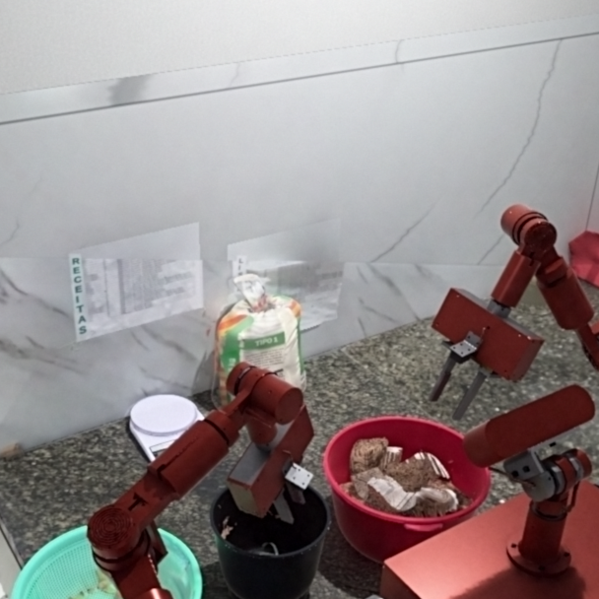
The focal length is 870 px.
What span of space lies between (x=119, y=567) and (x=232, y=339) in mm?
887

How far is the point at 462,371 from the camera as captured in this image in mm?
2145

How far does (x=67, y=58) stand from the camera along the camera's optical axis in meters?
1.531

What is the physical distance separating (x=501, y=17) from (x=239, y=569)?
56.63 inches

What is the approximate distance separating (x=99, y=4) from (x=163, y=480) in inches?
35.61

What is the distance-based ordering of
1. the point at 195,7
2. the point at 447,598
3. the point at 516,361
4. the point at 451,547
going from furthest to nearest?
the point at 195,7, the point at 516,361, the point at 451,547, the point at 447,598

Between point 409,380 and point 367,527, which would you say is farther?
point 409,380

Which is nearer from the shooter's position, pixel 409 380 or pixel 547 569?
pixel 547 569

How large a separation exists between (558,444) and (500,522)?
0.943m

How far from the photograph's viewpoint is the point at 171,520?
64.33 inches

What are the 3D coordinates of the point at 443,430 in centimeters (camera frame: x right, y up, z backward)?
(27.5, -25.0, -166.5)

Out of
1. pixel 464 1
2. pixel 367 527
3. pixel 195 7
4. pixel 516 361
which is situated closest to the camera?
pixel 516 361

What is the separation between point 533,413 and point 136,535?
474 mm

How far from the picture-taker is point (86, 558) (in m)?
1.464

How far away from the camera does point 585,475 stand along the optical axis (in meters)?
0.913

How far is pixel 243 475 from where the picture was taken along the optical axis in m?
1.214

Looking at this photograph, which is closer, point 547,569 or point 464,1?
point 547,569

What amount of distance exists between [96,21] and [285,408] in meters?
0.839

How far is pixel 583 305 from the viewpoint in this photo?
139.3cm

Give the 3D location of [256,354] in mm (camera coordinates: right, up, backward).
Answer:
(-93, -119, -1864)

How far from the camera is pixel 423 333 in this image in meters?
2.309

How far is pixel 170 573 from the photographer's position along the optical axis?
1450 millimetres

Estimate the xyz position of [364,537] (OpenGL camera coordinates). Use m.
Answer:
(0.112, -0.416, -1.508)
